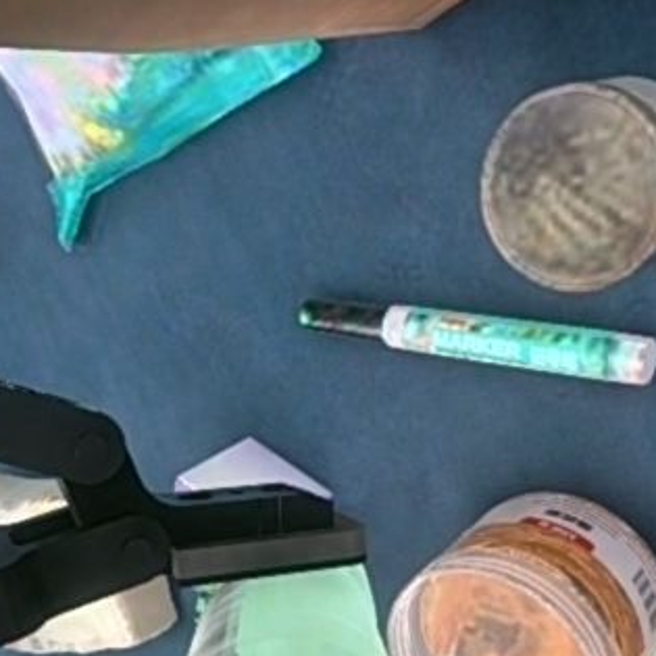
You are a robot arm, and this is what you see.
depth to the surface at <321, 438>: 43.9 centimetres
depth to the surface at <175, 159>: 44.4 centimetres
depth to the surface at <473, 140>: 36.2 centimetres
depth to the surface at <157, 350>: 48.5 centimetres
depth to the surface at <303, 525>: 18.1 centimetres
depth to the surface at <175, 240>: 45.7 centimetres
